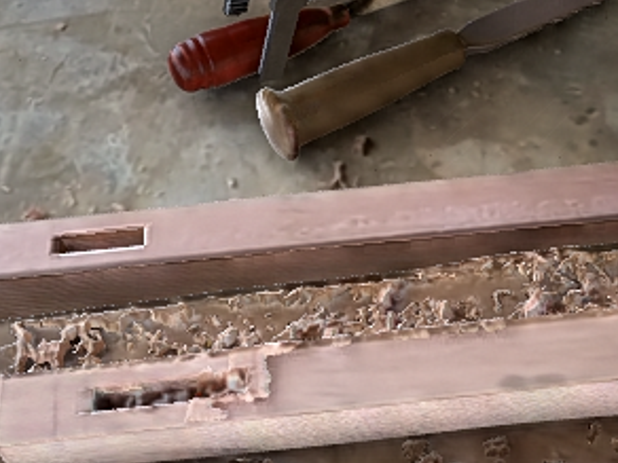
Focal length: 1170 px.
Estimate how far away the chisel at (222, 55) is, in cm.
65.7
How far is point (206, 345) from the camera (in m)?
0.501
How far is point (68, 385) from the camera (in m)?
0.458
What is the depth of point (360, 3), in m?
0.687
